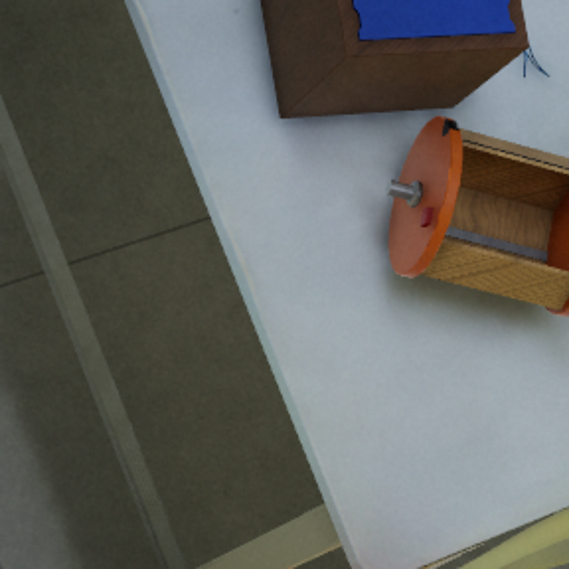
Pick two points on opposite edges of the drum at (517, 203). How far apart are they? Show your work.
Actual size ≈ 12.2 cm
Opposite edges: (495, 294), (532, 148)
Apparent size = √((532 - 495)² + (294 - 148)²) = 151 px
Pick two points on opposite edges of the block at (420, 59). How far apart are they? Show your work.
Actual size ≈ 19.9 cm
Opposite edges: (271, 59), (513, 59)
Apparent size = 513 - 271 = 242 px
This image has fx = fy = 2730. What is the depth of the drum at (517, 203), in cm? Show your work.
Distance = focal length · actual size / apparent size = 2730 · 12.2 / 151 = 220.6 cm
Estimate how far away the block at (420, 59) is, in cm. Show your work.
Distance = focal length · actual size / apparent size = 2730 · 19.9 / 242 = 224.5 cm
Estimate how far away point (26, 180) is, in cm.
270.1
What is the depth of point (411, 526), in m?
2.16
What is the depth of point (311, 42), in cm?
211.7
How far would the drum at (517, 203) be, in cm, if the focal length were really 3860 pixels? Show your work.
Distance = focal length · actual size / apparent size = 3860 · 12.2 / 151 = 311.9 cm
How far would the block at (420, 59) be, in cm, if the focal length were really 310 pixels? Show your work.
Distance = focal length · actual size / apparent size = 310 · 19.9 / 242 = 25.5 cm
